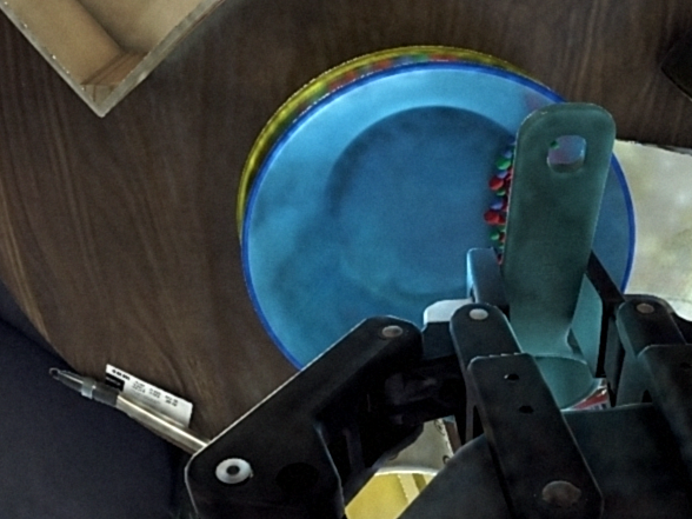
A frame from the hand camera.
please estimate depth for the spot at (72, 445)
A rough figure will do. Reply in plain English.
The spot at (72, 445) lies at roughly 48in from the camera.
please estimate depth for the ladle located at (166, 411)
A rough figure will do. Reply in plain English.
The ladle located at (166, 411) lies at roughly 18in from the camera.
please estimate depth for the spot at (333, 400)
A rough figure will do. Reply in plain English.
The spot at (333, 400) lies at roughly 4in from the camera.
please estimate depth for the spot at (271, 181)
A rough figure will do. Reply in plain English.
The spot at (271, 181) lies at roughly 10in from the camera.
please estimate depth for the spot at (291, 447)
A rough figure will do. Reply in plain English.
The spot at (291, 447) lies at roughly 4in from the camera.
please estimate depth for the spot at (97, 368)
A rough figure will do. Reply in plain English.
The spot at (97, 368) lies at roughly 17in from the camera.
